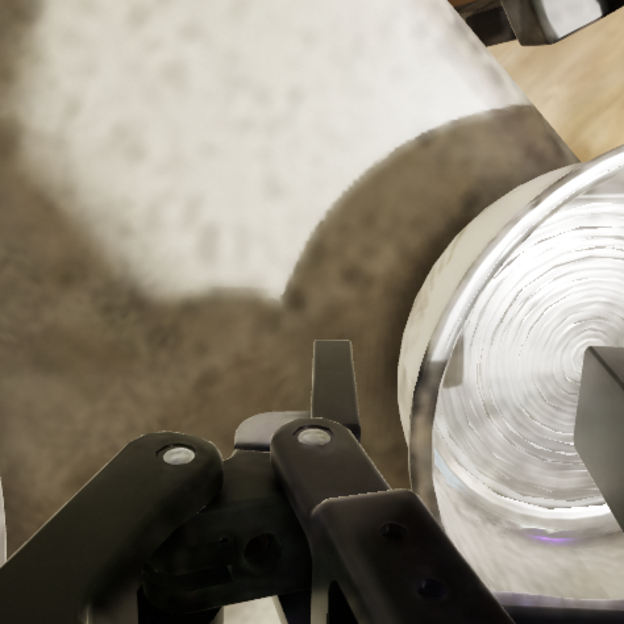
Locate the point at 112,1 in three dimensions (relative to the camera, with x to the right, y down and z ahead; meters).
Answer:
(-0.040, -0.062, 0.167)

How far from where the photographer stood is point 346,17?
0.581ft

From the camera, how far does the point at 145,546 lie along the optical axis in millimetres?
100

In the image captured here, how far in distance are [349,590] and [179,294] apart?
10.6 centimetres

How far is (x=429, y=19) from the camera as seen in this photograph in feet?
0.593

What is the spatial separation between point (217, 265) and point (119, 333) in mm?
26

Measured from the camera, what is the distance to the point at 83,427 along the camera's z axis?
0.188 m

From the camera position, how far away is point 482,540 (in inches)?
7.82

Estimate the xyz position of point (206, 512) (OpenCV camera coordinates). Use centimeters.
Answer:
(-1.4, 2.6, 11.3)

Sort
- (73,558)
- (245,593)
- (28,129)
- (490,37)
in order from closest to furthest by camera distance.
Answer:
(73,558) → (245,593) → (28,129) → (490,37)

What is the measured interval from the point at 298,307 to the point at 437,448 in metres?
0.048

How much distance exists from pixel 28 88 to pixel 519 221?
98 millimetres

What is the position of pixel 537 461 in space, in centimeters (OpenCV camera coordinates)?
(5.4, 3.5, 21.2)

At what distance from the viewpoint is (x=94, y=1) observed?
16.6cm

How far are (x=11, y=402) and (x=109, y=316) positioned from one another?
0.028 metres

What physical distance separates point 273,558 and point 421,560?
1.43 inches

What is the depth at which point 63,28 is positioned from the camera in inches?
6.54

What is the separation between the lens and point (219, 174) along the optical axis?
0.180 metres

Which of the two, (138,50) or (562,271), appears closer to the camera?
(138,50)

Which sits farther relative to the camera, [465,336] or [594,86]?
[594,86]

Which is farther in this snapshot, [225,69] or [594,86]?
[594,86]

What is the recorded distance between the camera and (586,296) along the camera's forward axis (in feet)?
0.664

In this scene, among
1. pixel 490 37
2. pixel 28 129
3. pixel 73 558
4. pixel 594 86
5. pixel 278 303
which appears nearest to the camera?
pixel 73 558
